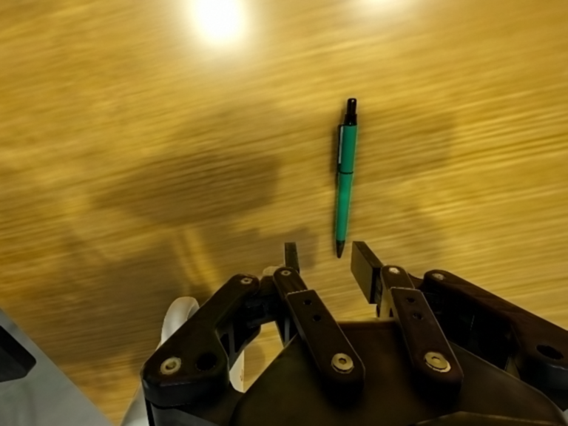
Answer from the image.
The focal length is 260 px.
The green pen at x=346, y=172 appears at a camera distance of 21 centimetres.
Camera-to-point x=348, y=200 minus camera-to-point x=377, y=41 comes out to 4 centimetres.
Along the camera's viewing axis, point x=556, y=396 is 7 centimetres out.
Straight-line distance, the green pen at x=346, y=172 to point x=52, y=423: 84 centimetres.
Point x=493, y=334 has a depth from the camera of 10 centimetres.
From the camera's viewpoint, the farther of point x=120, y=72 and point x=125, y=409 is point x=125, y=409.
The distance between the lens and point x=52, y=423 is 58 centimetres.
